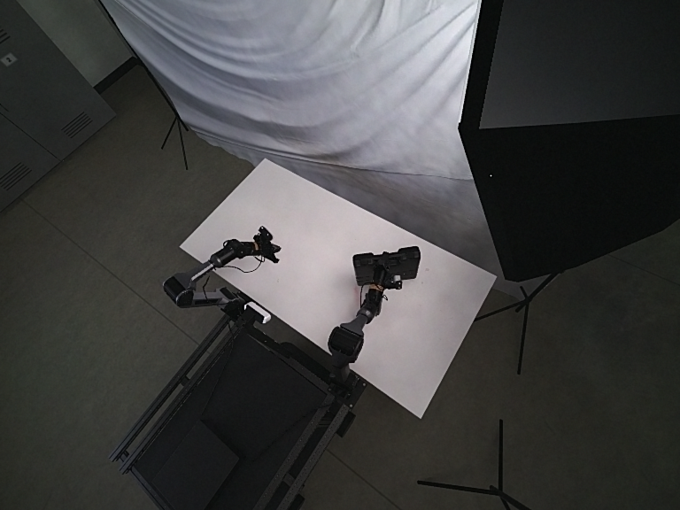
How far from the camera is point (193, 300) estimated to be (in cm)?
123.2

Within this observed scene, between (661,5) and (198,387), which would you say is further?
(198,387)

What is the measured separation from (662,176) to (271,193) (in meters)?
1.618

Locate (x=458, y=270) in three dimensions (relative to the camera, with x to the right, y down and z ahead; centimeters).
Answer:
(53.6, 7.0, 151.7)

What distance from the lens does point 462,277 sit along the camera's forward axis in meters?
1.500

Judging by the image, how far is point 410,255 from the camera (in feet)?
4.329

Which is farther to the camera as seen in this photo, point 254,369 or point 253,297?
point 253,297

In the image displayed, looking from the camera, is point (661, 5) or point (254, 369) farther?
point (254, 369)

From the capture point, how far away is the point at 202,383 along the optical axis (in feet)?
4.800

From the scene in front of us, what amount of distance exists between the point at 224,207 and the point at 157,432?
43.25 inches

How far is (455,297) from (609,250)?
882 millimetres

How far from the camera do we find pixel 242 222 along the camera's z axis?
1774 mm

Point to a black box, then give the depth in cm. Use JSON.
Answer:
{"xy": [187, 466], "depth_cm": 126.3}

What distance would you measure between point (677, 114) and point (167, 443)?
1749mm

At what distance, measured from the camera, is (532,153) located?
44.9cm

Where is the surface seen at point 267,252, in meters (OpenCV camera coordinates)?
(-0.298, -0.009, 1.383)

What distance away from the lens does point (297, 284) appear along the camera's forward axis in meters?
1.580

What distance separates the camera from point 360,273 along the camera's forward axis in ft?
4.528
